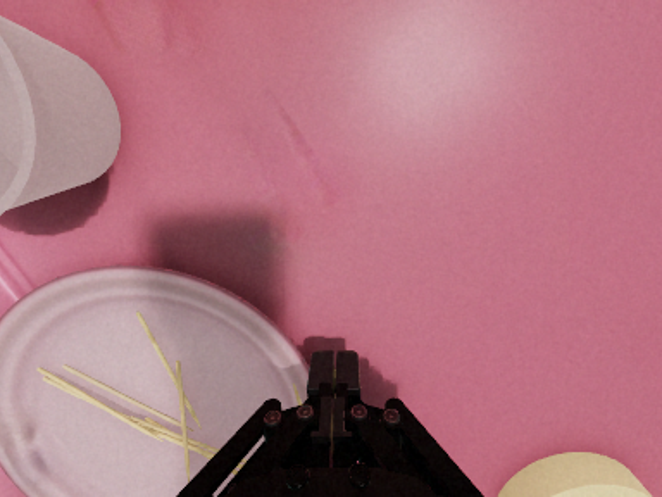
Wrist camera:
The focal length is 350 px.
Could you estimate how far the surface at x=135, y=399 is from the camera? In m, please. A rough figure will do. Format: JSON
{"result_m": 0.17}
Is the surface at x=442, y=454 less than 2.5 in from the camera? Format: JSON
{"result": false}
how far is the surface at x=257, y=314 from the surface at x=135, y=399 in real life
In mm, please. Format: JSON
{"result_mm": 77}
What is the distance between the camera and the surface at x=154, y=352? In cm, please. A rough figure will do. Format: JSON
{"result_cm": 16}
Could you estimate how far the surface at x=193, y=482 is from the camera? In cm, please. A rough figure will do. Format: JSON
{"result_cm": 9}
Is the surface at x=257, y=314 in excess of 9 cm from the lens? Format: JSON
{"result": true}
